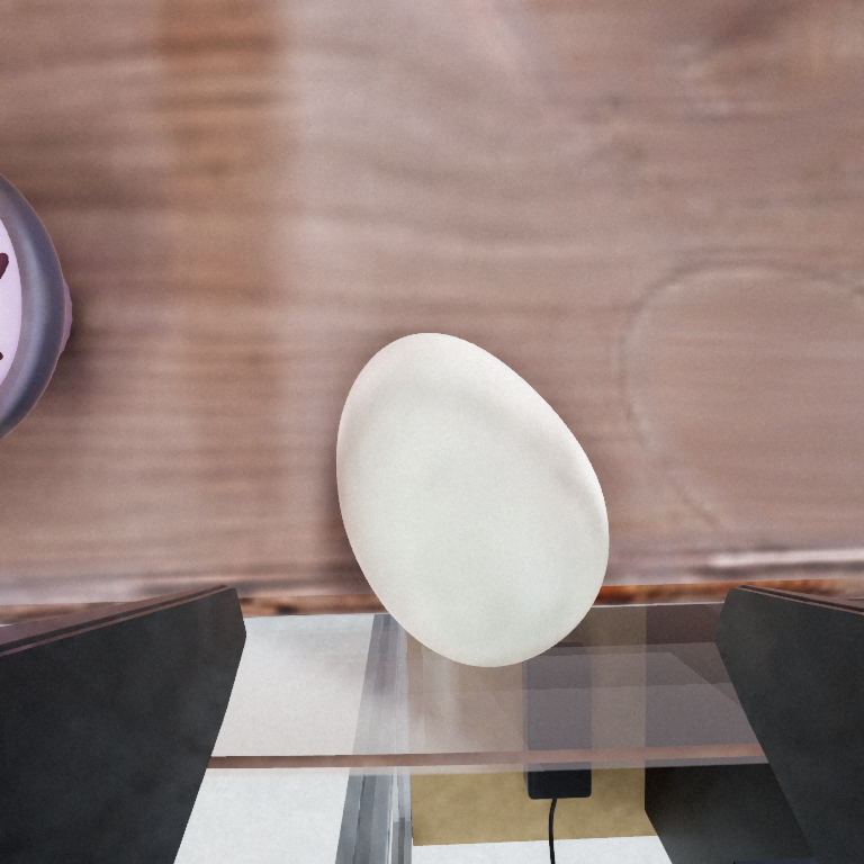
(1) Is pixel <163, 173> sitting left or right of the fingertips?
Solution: left
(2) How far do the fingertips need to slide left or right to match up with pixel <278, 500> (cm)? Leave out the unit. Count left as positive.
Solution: +3.7
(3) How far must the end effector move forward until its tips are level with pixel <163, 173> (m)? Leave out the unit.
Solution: 0.057
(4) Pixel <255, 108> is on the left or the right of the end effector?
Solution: left
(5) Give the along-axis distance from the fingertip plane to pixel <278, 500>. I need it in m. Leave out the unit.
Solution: 0.029
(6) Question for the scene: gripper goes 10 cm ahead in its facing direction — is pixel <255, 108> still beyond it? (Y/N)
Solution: N
